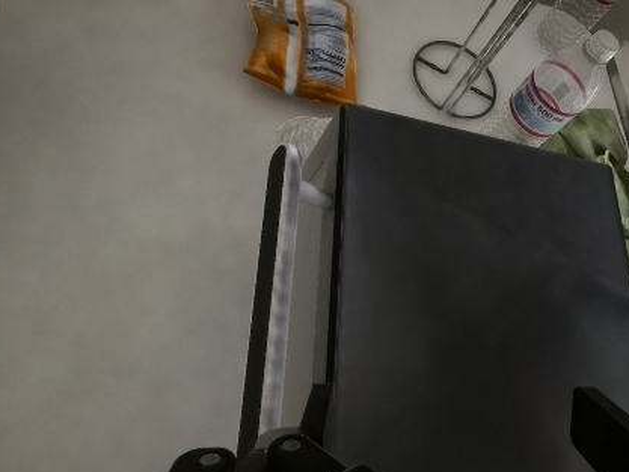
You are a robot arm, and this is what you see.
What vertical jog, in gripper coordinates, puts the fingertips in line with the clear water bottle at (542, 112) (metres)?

up: 0.163

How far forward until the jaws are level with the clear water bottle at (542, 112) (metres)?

0.291

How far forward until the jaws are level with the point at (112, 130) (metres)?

0.279

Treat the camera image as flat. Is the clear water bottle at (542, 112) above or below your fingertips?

above

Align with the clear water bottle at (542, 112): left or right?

right

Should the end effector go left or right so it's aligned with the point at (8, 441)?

left

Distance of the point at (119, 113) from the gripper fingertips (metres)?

0.427

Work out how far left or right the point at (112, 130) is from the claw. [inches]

left: 10.8

